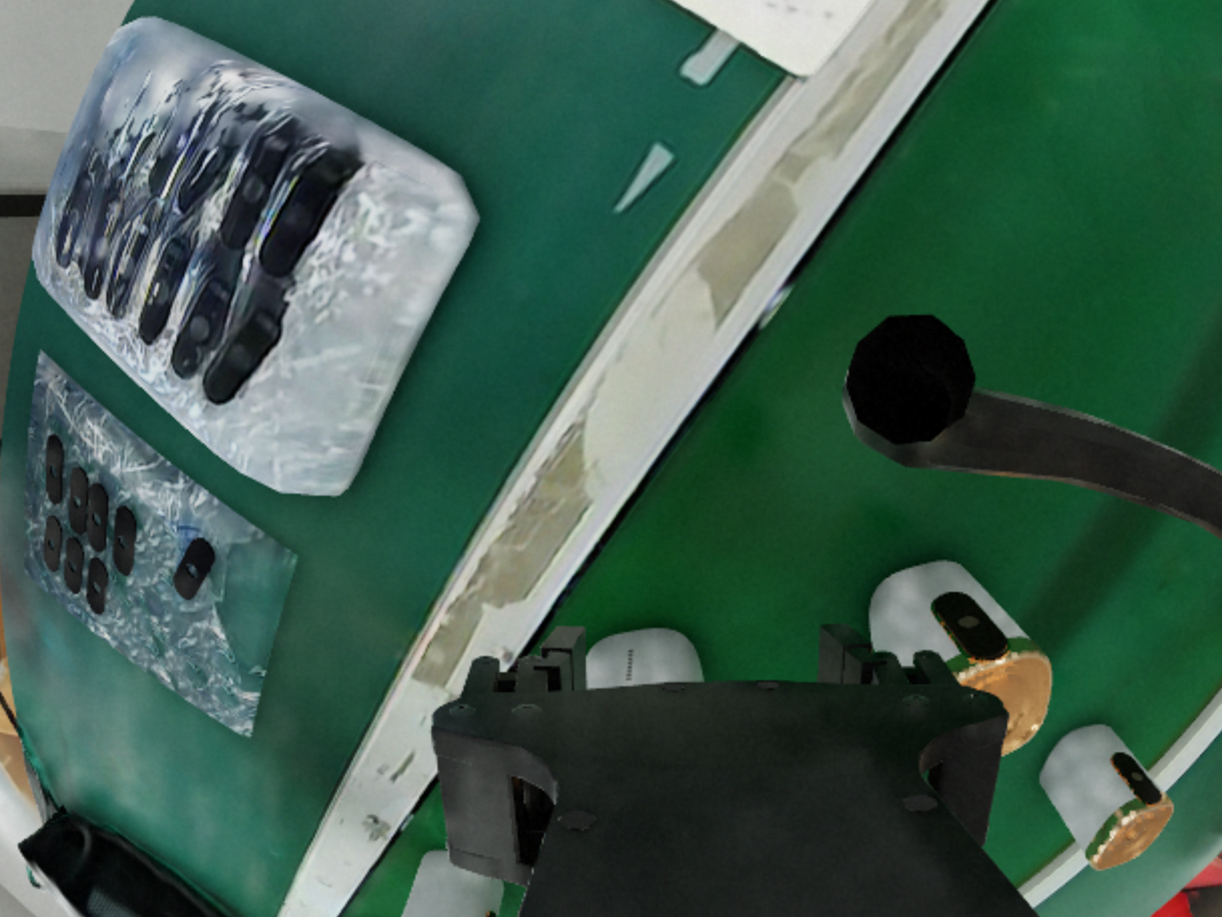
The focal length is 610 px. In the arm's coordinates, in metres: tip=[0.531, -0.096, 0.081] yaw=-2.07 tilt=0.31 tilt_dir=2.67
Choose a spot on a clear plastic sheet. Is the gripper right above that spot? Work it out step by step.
Clear plastic sheet: pixel (189, 651)
Going straight down, the gripper lands at: (689, 524)
Offset right in the picture ≈ -0.259 m
Offset up in the picture ≈ -0.073 m
Picture right, in the arm's axes = (cos(yaw), sin(yaw)) = (cos(-2.07), sin(-2.07)) = (-0.479, -0.878)
Picture up, in the arm's axes = (-sin(yaw), cos(yaw)) = (0.878, -0.479)
Move = offset right × picture right + offset up × picture up = -0.259 × (-0.479, -0.878) + (-0.073) × (0.878, -0.479) = (0.060, 0.262) m
New position = tip + move = (0.531, -0.096) + (0.060, 0.262) = (0.591, 0.166) m
Distance to move = √(0.060² + 0.262²) = 0.269 m
Lined up (within 0.02 m)? 0.269 ≥ 0.02, so no
